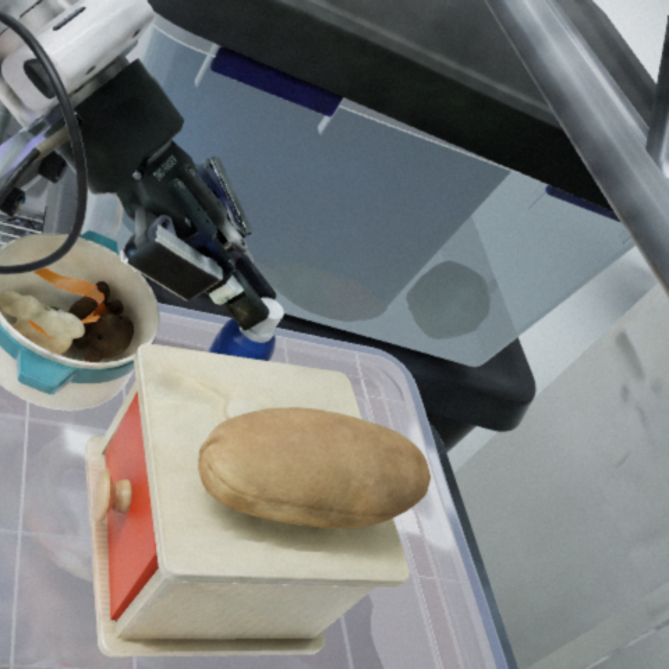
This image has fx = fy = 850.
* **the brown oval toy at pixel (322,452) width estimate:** 6.1 cm
